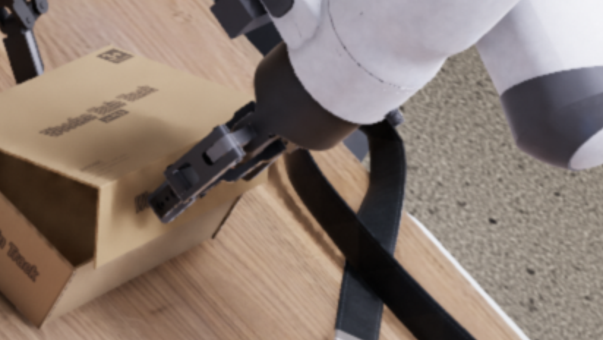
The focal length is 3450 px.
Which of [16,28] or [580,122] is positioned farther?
[16,28]

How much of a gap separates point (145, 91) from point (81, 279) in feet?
0.52

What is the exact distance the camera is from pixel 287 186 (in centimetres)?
254.8

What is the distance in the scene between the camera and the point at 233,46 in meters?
2.64

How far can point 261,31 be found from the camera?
2.90 m

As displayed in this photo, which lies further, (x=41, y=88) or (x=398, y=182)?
(x=398, y=182)

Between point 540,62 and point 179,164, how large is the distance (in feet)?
0.82

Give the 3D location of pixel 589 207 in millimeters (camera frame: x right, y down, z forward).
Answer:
(351, 46, 4210)

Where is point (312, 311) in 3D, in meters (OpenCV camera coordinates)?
(0.008, 0.101, 2.461)

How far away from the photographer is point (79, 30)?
256.6 cm

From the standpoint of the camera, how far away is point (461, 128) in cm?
420.5

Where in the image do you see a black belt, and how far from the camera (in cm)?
(357,321), 247.1 cm

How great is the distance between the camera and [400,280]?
2481mm

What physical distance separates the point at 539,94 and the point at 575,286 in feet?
6.37

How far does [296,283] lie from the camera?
8.120 ft

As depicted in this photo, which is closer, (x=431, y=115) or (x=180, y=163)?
(x=180, y=163)

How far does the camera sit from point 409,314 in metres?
2.48

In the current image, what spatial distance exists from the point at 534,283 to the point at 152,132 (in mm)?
1768
